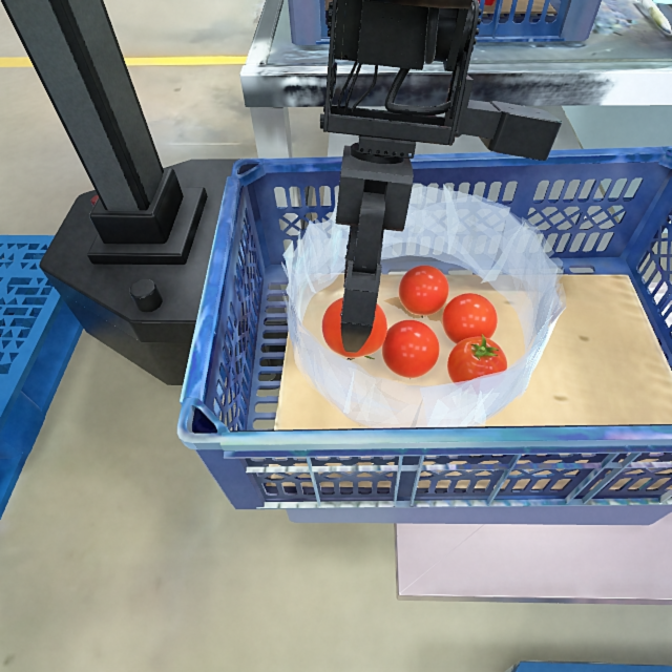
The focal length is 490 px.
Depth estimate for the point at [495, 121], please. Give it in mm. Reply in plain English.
Somewhere near 355mm.

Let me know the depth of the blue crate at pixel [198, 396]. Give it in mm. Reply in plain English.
Close to 369mm.

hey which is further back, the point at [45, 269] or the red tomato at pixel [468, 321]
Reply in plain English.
The point at [45, 269] is further.

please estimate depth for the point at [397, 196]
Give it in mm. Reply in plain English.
369mm from the camera.

